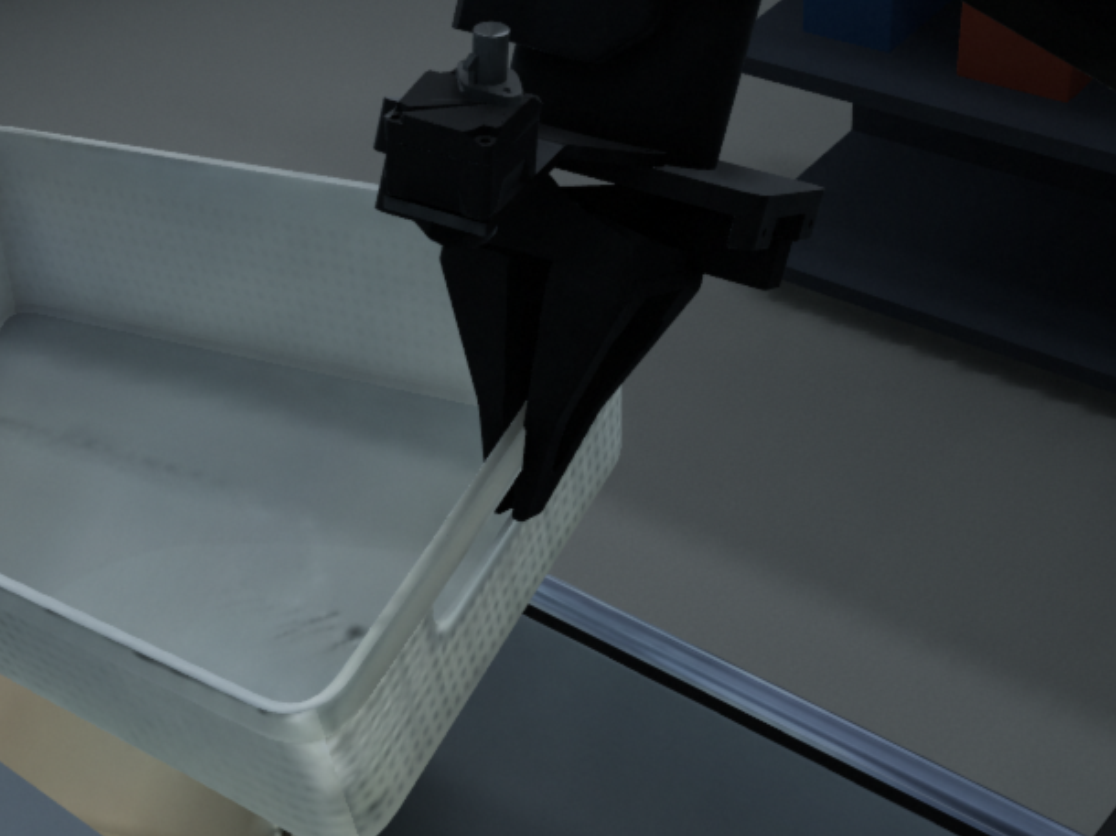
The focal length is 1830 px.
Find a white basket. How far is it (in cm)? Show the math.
Location: (295, 452)
Endpoints: (7, 678), (324, 175)
Apparent size = √((324 − 7)² + (678 − 175)²) = 595 px
Real size ≈ 18.5 cm
Distance from the camera = focal length × real size / apparent size = 1830 × 18.5 / 595 = 56.9 cm
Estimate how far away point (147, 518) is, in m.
0.588
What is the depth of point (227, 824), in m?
0.586
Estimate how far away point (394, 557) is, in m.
0.551
